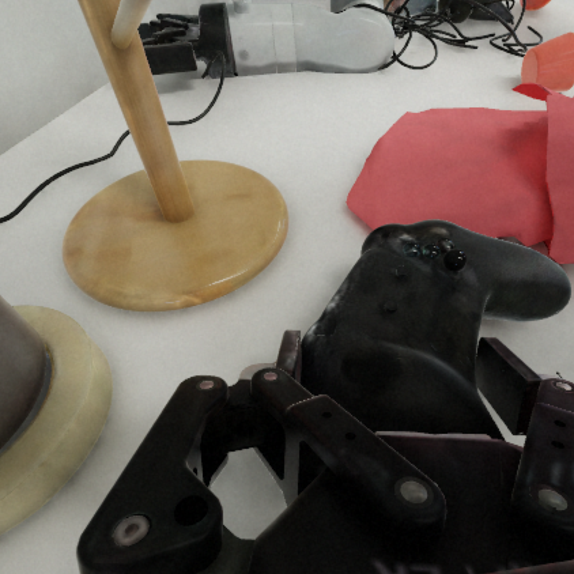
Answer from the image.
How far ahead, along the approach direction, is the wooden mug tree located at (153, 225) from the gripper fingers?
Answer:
Roughly 11.4 cm.
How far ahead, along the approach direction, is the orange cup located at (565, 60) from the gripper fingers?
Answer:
Roughly 30.0 cm.
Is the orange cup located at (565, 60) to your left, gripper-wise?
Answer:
no
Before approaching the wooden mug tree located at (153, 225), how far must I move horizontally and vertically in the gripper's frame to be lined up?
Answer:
Shift 15.0 cm to the left and 4.0 cm up.
